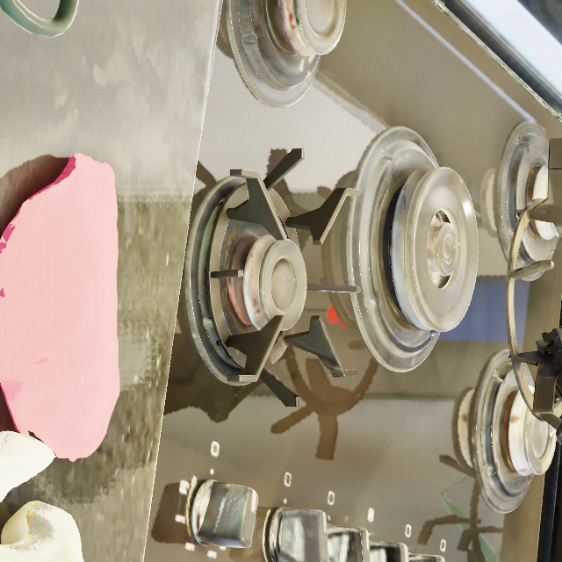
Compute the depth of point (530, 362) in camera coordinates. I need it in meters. about 1.74m
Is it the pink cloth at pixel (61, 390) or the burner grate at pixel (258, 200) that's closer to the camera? the pink cloth
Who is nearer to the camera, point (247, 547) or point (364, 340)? point (247, 547)
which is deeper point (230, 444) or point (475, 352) point (475, 352)
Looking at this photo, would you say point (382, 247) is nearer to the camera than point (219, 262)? no
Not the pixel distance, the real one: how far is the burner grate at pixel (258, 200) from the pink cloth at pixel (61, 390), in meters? about 0.29m
